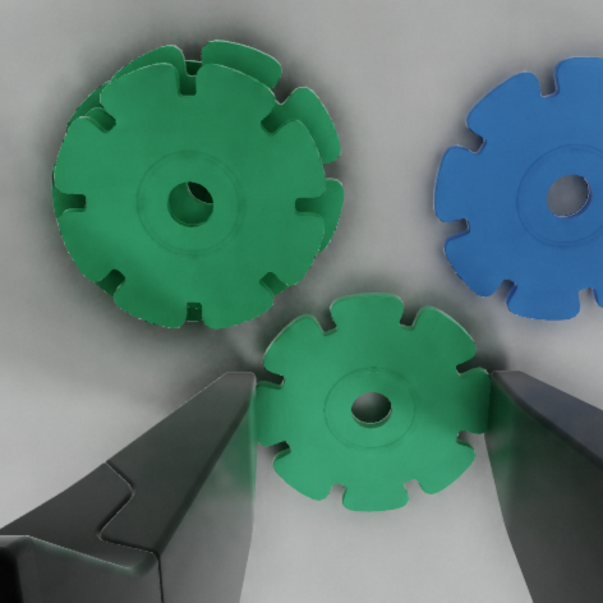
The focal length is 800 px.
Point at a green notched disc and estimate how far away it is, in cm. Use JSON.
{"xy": [314, 424], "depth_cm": 11.1}
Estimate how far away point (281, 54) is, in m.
0.097
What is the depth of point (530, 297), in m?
0.105
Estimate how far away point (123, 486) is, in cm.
7.2
